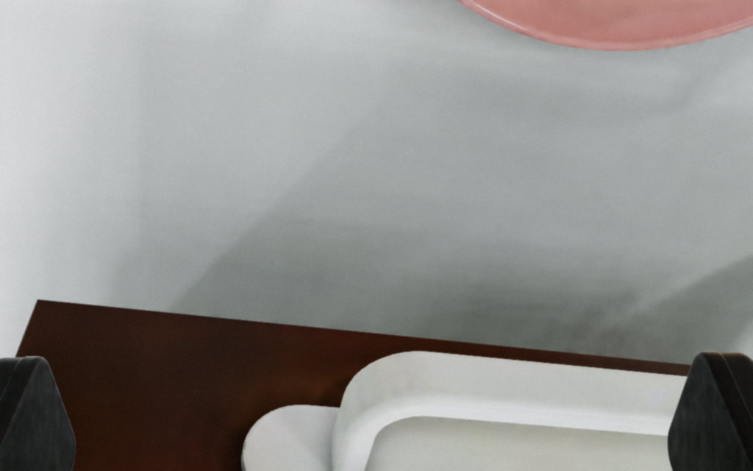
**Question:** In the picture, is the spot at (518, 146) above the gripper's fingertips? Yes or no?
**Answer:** yes

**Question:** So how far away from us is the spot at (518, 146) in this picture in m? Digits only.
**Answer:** 0.331

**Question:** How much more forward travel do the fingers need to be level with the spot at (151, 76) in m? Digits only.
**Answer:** 0.183

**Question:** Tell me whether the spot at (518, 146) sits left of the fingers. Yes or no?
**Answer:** no

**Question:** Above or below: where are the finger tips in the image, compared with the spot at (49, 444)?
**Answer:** above

